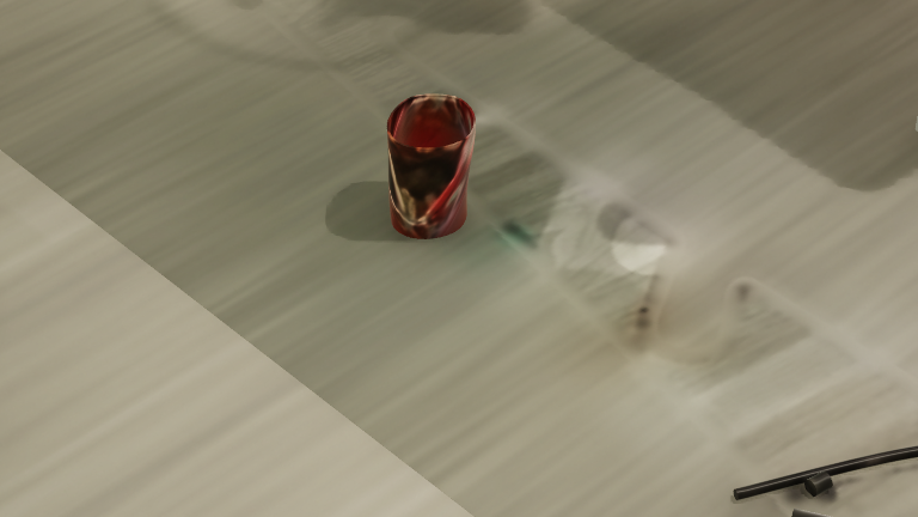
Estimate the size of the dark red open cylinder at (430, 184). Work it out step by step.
Actual size ≈ 10.4 cm
Opposite edges: (430, 94), (430, 239)
Size in the image = 239 - 94 = 145 px
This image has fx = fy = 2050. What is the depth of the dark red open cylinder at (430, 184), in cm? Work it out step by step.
Depth = focal length * actual size / size in the image = 2050 * 10.4 / 145 = 147.0 cm
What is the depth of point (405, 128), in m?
1.485
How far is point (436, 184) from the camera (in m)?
1.449
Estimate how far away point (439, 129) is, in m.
1.496
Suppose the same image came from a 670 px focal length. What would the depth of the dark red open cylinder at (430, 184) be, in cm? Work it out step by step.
Depth = focal length * actual size / size in the image = 670 * 10.4 / 145 = 48.1 cm
